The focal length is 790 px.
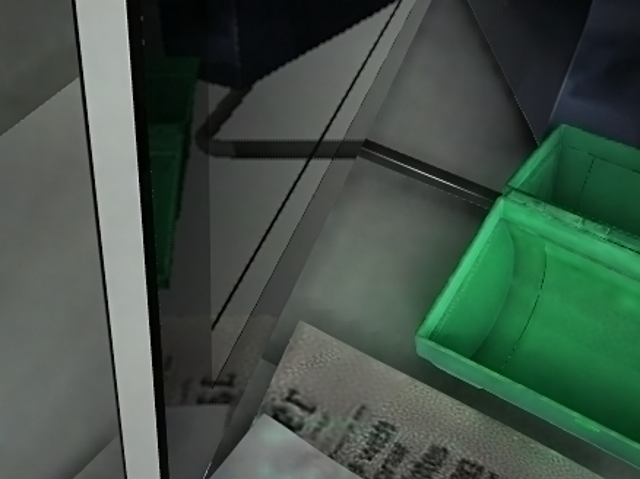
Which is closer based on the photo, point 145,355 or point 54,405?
point 145,355

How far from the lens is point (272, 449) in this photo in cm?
25.8

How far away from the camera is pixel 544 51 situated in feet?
1.51

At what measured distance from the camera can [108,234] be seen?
0.16 metres

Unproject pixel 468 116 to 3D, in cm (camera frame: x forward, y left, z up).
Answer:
(50.5, -9.5, 7.9)

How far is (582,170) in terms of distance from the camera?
15.26 inches

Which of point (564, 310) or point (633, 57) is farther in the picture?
point (633, 57)

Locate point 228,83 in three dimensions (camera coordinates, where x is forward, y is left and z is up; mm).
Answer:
(182, 21, 36)

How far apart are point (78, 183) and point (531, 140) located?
0.27 metres

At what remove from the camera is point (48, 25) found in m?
0.54

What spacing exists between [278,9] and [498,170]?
27.4cm

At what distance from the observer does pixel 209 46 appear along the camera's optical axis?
16.5 cm

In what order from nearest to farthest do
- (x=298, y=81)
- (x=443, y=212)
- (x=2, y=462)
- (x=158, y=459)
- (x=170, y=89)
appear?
(x=170, y=89) → (x=158, y=459) → (x=298, y=81) → (x=2, y=462) → (x=443, y=212)

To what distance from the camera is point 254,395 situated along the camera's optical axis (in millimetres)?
291

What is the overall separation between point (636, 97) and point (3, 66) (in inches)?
14.98

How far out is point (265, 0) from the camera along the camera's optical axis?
0.20 m

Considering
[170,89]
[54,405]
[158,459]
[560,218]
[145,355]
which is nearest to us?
[170,89]

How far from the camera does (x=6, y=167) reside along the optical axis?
40.9 centimetres

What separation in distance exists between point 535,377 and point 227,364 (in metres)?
0.14

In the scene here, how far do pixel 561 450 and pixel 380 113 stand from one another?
0.26 metres

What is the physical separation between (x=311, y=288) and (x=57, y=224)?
4.94 inches

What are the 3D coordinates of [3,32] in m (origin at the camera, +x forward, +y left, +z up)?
(0.485, 0.196, 0.128)

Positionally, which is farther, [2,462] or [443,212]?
[443,212]
